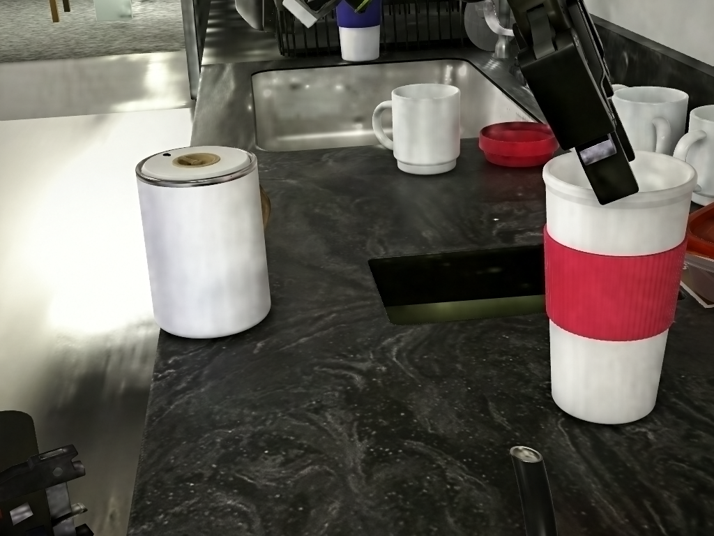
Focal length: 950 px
Taking depth into account, what's the distance between the white mug seen at (428, 139) and pixel (404, 130)? Answer: 3.0 centimeters
Roughly how far is pixel (613, 303) from pixel (496, 112) in the actual scene? Answer: 98.3 centimeters
How far back from the lens is the white mug seen at (428, 139)? Answer: 107.0 centimeters
Pick the nearer of pixel (542, 118) and pixel (35, 420). Answer: pixel (542, 118)
Please tell me whether the red lid seen at (510, 138) or pixel (496, 112) is farther from the camera. Answer: pixel (496, 112)
I want to know how far pixel (404, 130) is from the camera. Answer: 107.7 centimeters
Answer this for the image: pixel (613, 303) closer to the camera than pixel (285, 204)? Answer: yes
